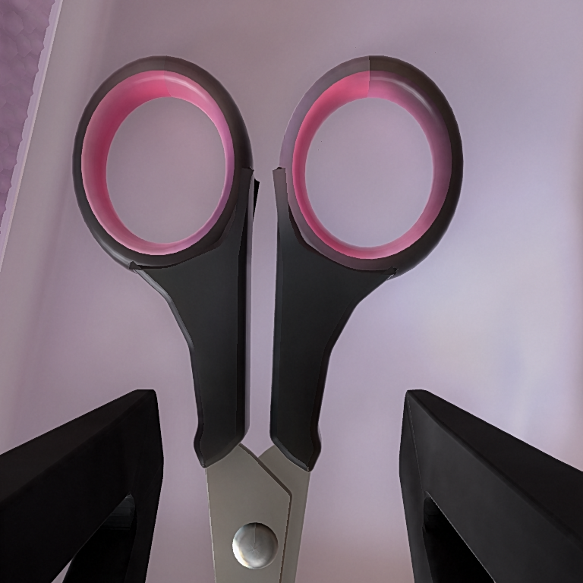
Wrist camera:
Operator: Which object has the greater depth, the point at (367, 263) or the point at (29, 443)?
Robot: The point at (367, 263).
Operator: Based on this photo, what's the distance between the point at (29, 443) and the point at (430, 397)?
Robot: 4.6 cm.
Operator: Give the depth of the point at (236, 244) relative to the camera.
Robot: 8.6 cm.
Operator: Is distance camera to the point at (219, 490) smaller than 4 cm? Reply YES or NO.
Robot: NO.
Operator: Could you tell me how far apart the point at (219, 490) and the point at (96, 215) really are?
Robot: 4.6 cm.
